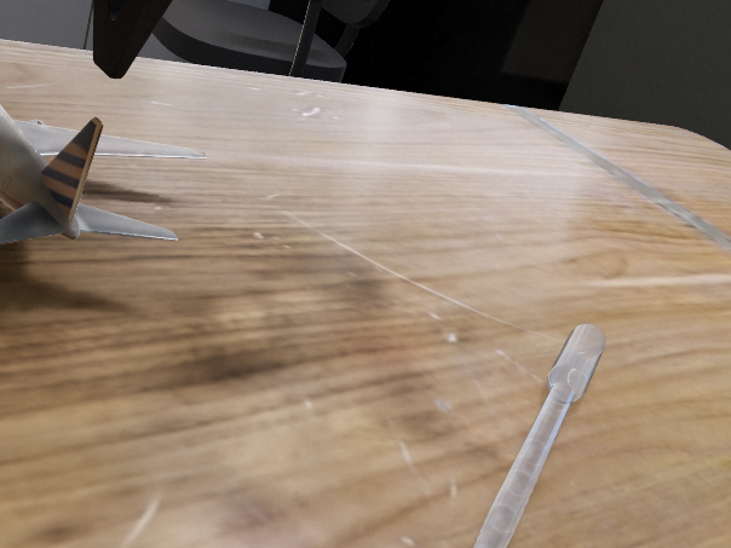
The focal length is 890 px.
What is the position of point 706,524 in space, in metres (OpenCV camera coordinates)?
(0.089, 0.066, 0.232)

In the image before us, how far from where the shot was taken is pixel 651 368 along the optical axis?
11.95 inches

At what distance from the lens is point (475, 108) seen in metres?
0.552

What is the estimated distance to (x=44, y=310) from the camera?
0.227m

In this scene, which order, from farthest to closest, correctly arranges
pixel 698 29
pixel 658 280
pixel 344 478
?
pixel 698 29 > pixel 658 280 > pixel 344 478

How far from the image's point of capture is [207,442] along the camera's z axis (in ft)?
0.662

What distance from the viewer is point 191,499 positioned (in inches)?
7.28

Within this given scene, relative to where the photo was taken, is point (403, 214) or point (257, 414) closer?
point (257, 414)

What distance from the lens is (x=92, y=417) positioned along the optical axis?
0.198 metres

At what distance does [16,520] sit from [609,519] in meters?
0.137

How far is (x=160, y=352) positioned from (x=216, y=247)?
6.5cm

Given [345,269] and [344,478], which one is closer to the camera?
[344,478]

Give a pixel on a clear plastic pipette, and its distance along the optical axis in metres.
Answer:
(502, 525), 0.195 metres

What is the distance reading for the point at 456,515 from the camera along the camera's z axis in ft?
0.672

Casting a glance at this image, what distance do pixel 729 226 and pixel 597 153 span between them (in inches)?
3.77

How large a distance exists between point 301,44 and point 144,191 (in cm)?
173.2

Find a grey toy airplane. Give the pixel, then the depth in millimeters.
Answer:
(5, 156), 244 millimeters

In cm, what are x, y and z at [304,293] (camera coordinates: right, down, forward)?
(-1.9, 0.6, 27.5)

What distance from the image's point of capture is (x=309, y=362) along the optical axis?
0.795ft
